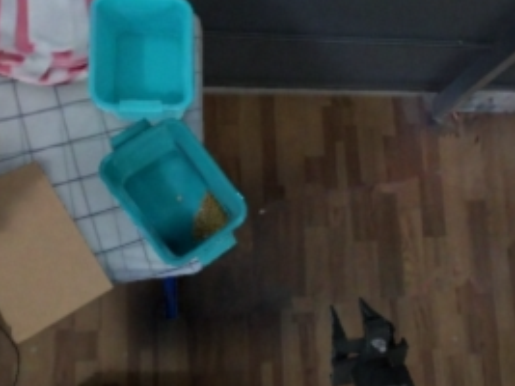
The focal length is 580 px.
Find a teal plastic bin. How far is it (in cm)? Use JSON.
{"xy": [143, 68], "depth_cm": 96.9}
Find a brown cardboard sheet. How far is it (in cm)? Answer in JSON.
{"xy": [53, 280], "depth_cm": 87.6}
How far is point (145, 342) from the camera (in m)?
1.597
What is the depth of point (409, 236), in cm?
183.0
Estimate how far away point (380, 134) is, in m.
1.873
